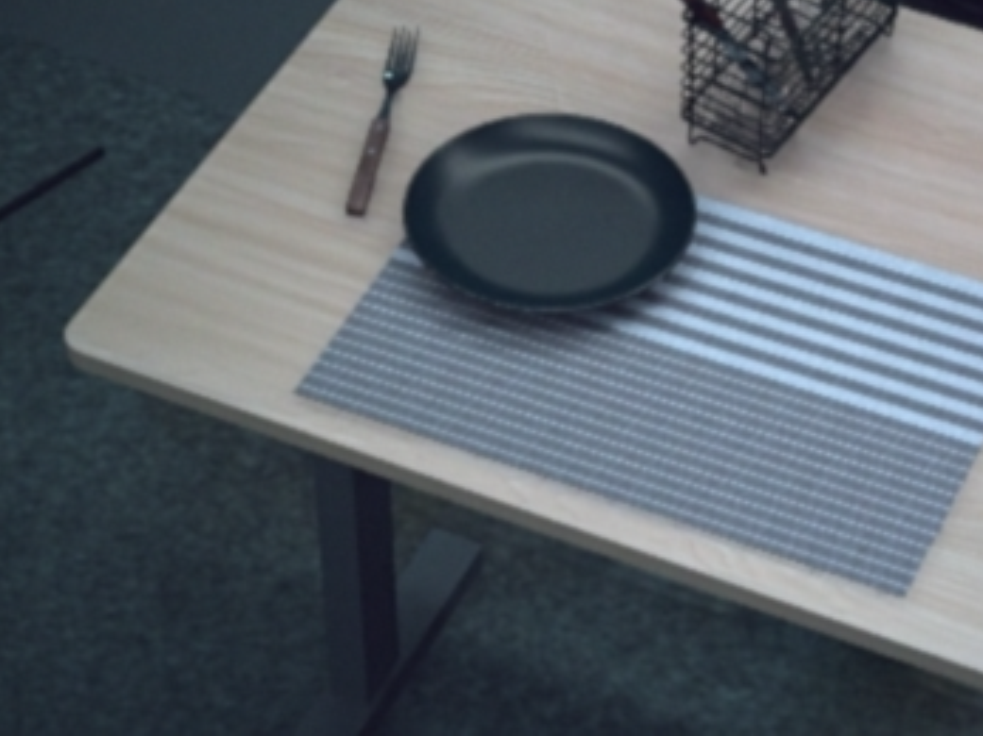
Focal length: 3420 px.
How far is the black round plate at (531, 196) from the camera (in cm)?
245.4
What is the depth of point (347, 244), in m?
2.47
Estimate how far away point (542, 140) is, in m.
2.54
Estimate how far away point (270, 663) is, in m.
3.03
